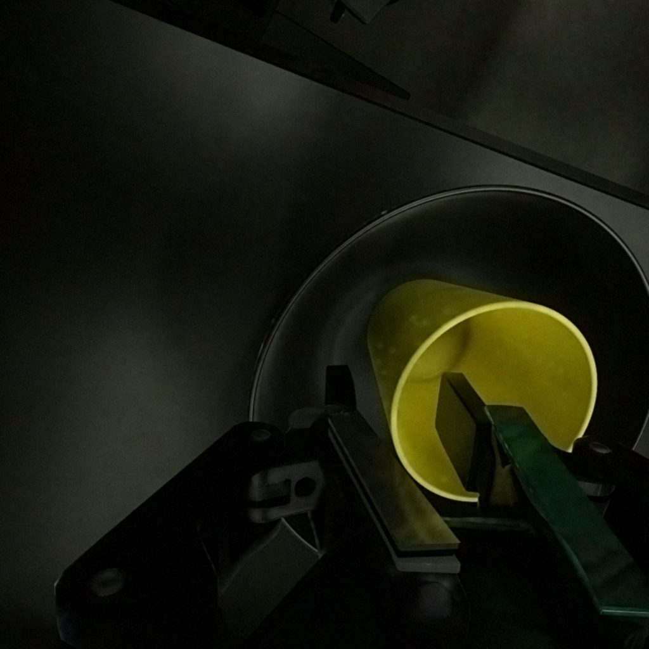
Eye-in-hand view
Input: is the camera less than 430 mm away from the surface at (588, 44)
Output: nope
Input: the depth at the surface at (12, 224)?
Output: 21.4 cm
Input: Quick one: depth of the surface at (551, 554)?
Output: 8.1 cm
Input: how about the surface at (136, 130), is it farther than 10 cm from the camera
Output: yep
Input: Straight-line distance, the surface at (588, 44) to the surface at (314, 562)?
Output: 106.2 cm
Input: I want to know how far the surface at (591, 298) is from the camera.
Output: 22.8 cm
